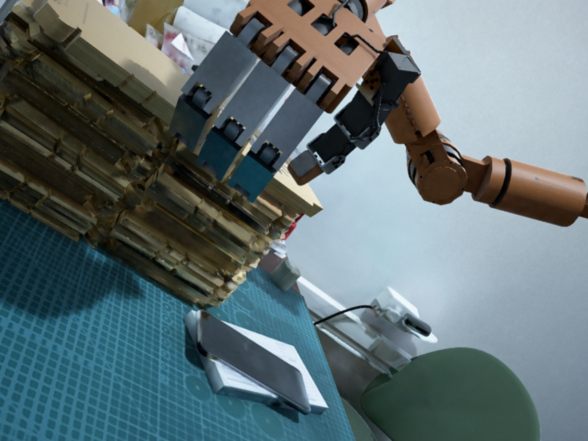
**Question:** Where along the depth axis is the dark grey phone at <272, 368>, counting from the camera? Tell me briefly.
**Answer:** The camera sees the dark grey phone at <272, 368> at a depth of 700 mm.

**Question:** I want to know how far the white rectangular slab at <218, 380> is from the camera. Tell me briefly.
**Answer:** Looking through the camera, the white rectangular slab at <218, 380> is about 614 mm away.

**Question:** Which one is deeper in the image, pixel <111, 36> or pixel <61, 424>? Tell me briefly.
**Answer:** Between pixel <61, 424> and pixel <111, 36>, the more distant from the lens is pixel <111, 36>.

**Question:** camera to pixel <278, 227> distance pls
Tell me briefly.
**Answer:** In camera coordinates, pixel <278, 227> has a depth of 711 mm.

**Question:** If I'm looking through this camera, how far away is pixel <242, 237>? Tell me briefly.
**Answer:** From the lens, pixel <242, 237> is about 699 mm away.

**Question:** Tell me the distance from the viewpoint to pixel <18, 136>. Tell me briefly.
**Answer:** The distance from the camera to pixel <18, 136> is 584 mm.

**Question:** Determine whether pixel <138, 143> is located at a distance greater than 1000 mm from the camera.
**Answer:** No

